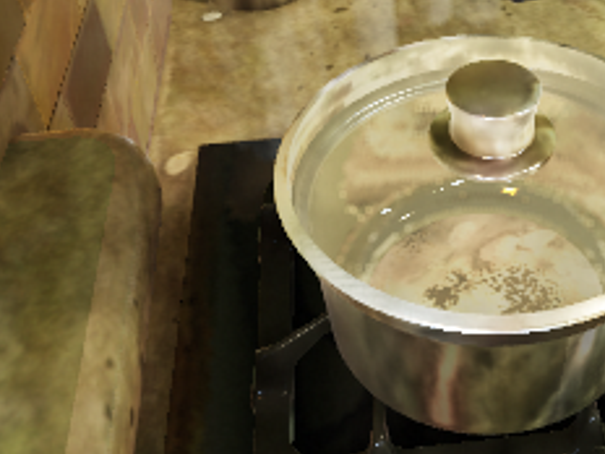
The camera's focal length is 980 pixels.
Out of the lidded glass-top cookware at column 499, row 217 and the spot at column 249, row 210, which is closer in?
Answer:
the lidded glass-top cookware at column 499, row 217
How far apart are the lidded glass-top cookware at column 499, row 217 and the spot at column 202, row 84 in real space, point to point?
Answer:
around 421 mm
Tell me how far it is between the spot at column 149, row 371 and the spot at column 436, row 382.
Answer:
around 214 mm
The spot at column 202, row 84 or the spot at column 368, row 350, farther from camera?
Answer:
the spot at column 202, row 84
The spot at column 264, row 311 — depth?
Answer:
around 554 mm
